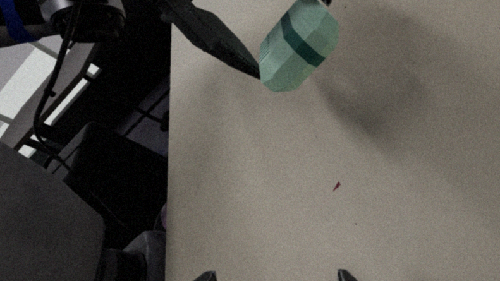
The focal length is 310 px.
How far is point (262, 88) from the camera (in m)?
0.32
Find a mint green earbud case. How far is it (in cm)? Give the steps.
Position in the image: (319, 30)
Edges: (263, 84), (327, 10)
Span in pixels = sqrt((327 - 263)^2 + (84 - 10)^2) = 98 px
Physical span ≈ 4.5 cm
Depth = focal length * physical span / span in pixels = 310 * 4.5 / 98 = 14.2 cm
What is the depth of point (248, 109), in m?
0.31
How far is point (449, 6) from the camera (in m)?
0.21
